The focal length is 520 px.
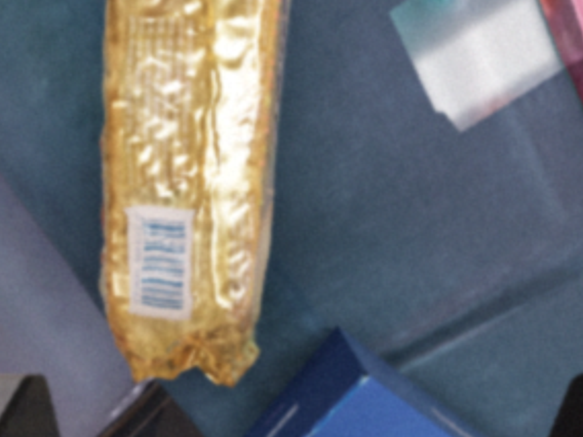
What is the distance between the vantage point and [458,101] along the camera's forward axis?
0.711ft

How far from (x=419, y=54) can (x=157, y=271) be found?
127 millimetres

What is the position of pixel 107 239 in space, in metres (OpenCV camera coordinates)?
(-0.061, 0.008, 0.165)

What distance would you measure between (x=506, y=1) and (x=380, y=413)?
6.17 inches

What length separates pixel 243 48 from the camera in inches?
6.12

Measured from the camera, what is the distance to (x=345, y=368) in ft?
0.64

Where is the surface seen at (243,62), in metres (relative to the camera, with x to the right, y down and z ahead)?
(-0.015, -0.042, 0.156)

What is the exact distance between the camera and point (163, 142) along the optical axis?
0.522 feet

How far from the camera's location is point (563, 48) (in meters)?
0.21

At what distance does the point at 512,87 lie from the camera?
0.715 feet

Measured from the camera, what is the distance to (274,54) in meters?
0.16

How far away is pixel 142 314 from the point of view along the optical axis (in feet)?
0.56
